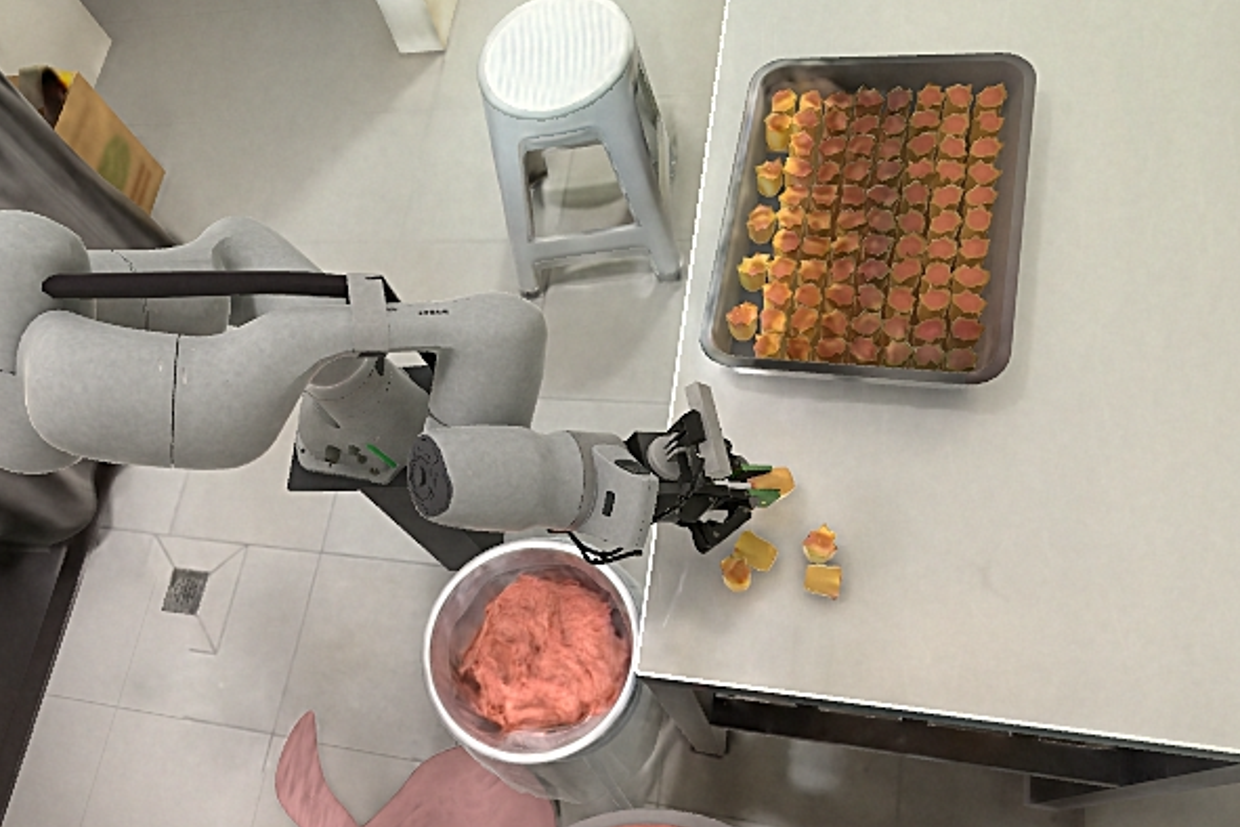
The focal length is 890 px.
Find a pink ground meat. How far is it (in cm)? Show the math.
Location: (500, 668)
Endpoints: (459, 724), (605, 577)
Span in the image = √((605 - 459)² + (724 - 577)²) = 207 px
Actual span ≈ 27.8 cm
Distance = focal length · actual span / span in the image = 890 · 27.8 / 207 = 119.5 cm
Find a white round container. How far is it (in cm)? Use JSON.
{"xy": [536, 756], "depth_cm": 110.2}
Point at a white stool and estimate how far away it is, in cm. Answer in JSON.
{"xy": [531, 72], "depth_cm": 160.3}
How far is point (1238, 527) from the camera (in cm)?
78.8
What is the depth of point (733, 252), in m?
0.961
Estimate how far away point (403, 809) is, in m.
1.718
